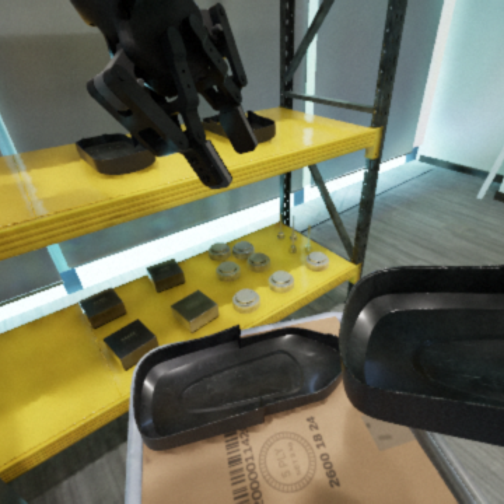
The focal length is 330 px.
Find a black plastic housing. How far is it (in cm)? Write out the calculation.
Position in the image: (164, 388)
Opposite edges: (223, 330), (249, 426)
Span in the image = √((249 - 223)² + (426 - 330)²) = 99 px
Real span ≈ 14.8 cm
Distance = focal length × real span / span in the image = 330 × 14.8 / 99 = 49.3 cm
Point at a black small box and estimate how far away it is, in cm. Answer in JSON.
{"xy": [98, 310], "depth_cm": 107.2}
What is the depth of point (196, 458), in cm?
40.5
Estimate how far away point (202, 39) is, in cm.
22.2
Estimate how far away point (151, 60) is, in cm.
19.7
